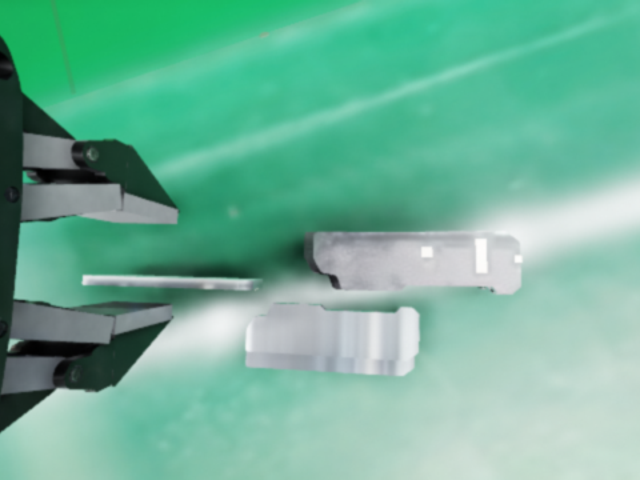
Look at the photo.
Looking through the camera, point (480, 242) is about 0.128m away.
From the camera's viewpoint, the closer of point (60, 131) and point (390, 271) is point (60, 131).
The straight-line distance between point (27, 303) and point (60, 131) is 0.047m.
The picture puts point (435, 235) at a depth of 0.131m.
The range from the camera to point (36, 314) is 0.092m.
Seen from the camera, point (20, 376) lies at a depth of 0.093m.
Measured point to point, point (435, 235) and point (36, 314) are 0.115m apart.
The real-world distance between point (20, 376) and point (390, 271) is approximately 0.106m.
